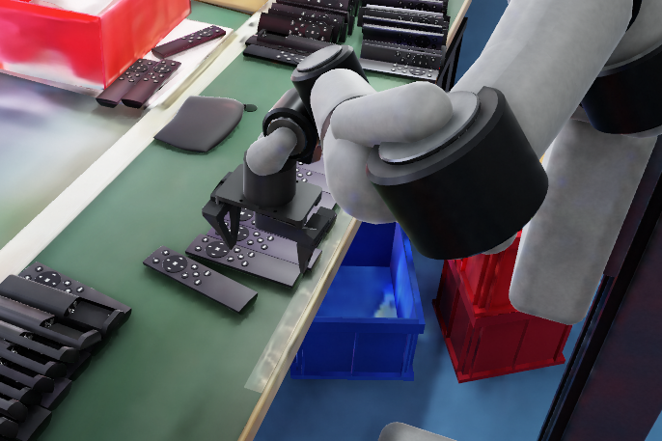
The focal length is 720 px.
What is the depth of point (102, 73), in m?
1.342
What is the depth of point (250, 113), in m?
1.357
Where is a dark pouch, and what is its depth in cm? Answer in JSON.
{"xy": [213, 125], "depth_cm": 128.0}
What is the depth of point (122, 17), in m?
1.350
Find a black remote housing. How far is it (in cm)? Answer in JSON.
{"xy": [89, 311], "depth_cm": 92.5}
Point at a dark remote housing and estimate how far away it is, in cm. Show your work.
Location: (241, 259)
Edges: (191, 243), (301, 278)
Apparent size = √((301 − 191)² + (278 − 243)²) = 115 px
Real size ≈ 17.1 cm
Depth = focal length × real size ÷ apparent size = 720 × 17.1 ÷ 115 = 107.1 cm
